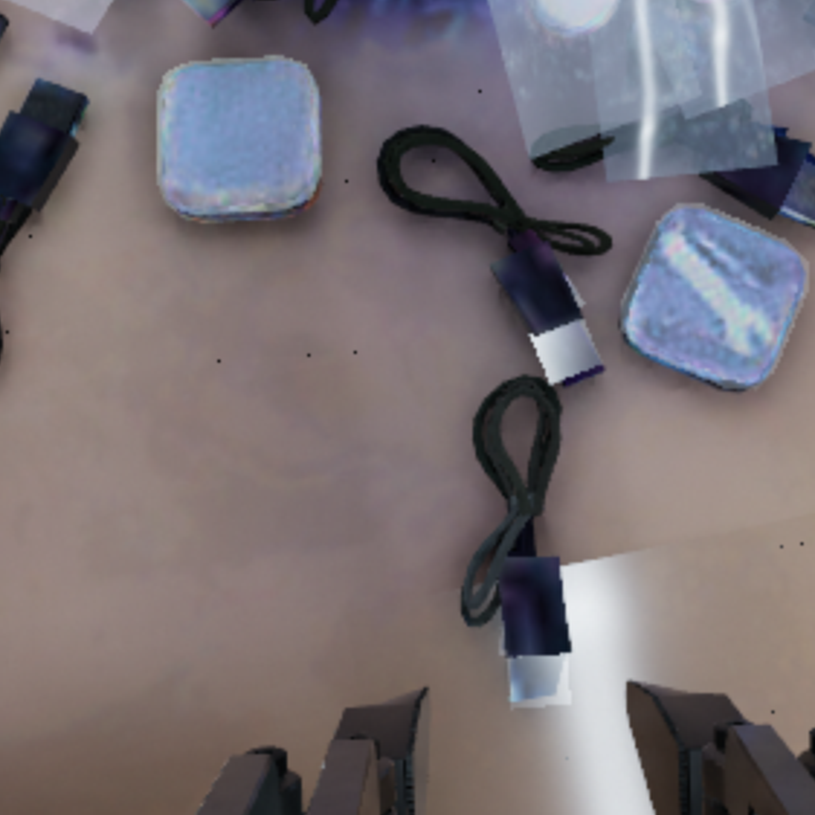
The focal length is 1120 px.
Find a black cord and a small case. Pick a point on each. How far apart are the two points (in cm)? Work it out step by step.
Black cord: pixel (543, 659), depth ≈ 25.4 cm
Small case: pixel (738, 317), depth ≈ 26.8 cm
Difference across the image ≈ 9.2 cm
Depth difference = 26.8 - 25.4 = 1.4 cm
Straight-line distance = √(difference across the image² + depth difference²) = √(9.2² + 1.4²) = 9.3 cm
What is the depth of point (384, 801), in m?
0.155
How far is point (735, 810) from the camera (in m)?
0.147
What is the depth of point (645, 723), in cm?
19.8
